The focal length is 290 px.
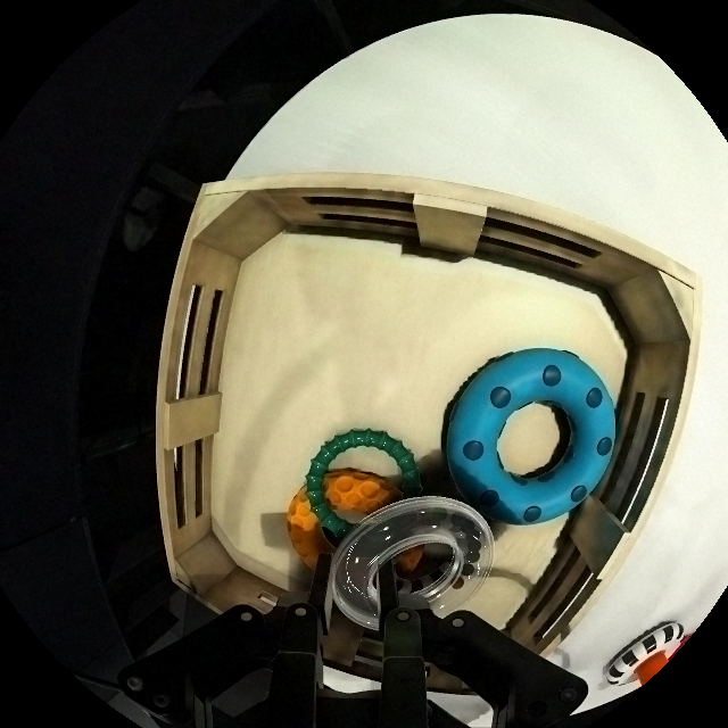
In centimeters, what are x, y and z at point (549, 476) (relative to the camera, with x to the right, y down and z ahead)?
(9.9, 6.0, 12.6)

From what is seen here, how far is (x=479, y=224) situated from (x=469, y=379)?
0.081 metres

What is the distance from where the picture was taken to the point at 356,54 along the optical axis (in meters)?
0.160

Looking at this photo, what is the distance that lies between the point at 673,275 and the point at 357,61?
0.282 metres

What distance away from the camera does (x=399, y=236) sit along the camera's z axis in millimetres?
158

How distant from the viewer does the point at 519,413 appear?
0.145 meters

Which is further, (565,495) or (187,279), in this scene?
(187,279)

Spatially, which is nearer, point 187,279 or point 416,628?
point 416,628

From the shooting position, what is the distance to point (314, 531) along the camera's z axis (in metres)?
0.160

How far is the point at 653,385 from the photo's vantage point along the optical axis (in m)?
0.101

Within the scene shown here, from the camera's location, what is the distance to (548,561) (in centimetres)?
14.0

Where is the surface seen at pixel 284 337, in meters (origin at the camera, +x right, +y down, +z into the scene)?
(-0.049, -0.017, 0.178)

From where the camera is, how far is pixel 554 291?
13.7 centimetres

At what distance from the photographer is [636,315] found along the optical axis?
112mm

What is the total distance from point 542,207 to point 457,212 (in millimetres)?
36

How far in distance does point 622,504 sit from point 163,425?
0.267 m
